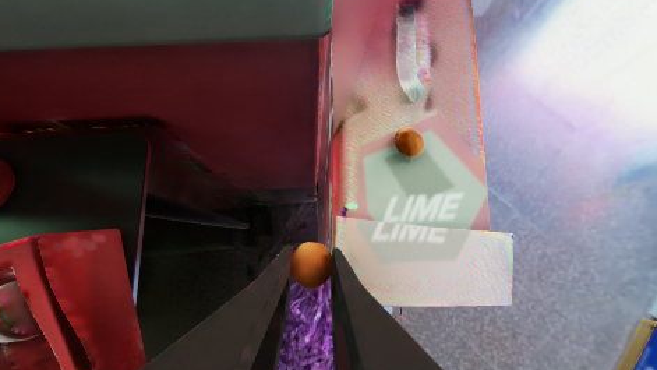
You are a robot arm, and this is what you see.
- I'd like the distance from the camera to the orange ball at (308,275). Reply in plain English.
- 9.9 cm.
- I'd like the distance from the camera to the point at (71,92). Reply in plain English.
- 21.0 cm.
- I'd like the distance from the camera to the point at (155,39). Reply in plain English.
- 15.6 cm.
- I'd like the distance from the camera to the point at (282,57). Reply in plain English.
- 19.7 cm.
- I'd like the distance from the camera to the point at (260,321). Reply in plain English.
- 5.6 cm.
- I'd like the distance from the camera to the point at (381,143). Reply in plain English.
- 15.5 cm.
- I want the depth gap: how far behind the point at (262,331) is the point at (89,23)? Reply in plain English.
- Around 8.1 cm deeper.
